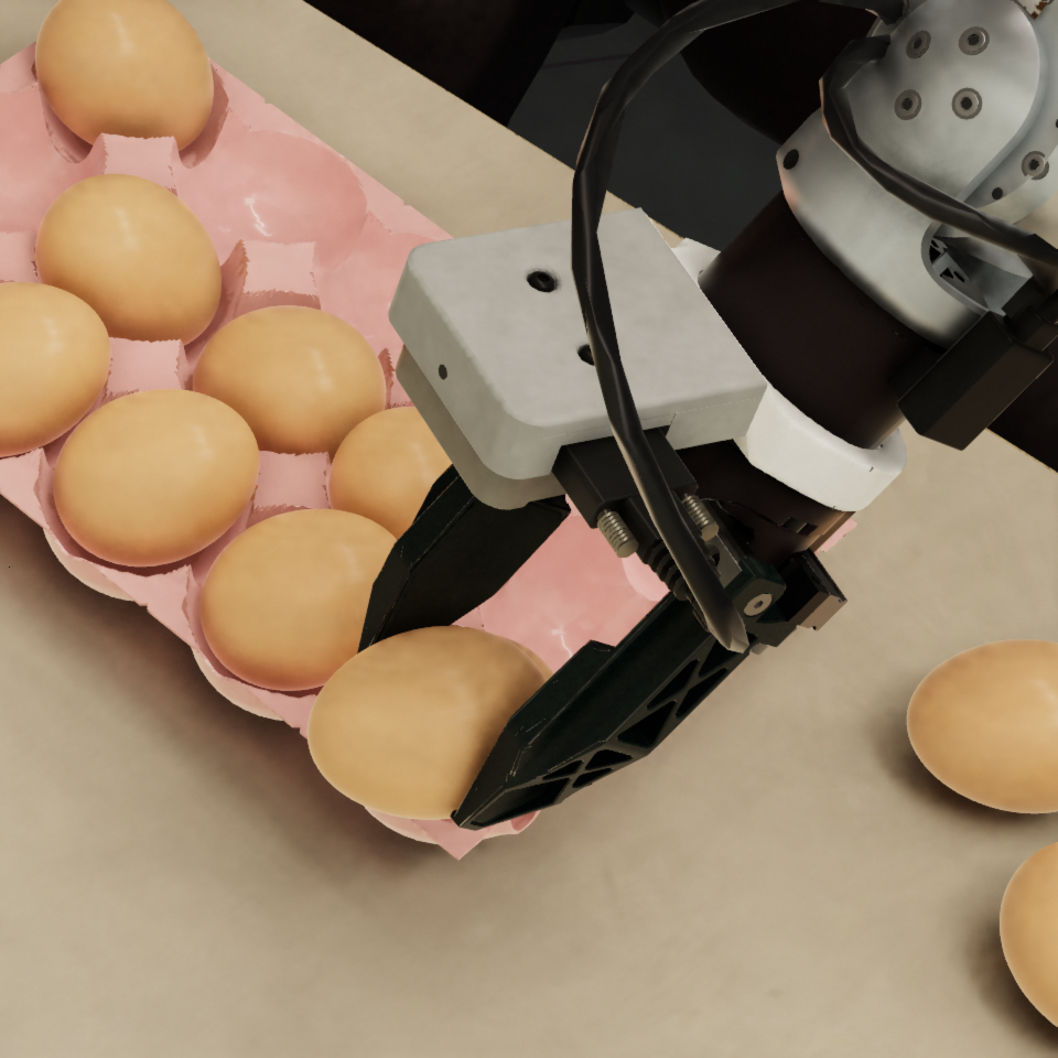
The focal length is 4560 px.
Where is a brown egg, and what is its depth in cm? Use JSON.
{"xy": [136, 476], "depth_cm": 101.9}
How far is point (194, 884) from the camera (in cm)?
100.5
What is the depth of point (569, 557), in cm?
104.9
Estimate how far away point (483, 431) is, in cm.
83.3
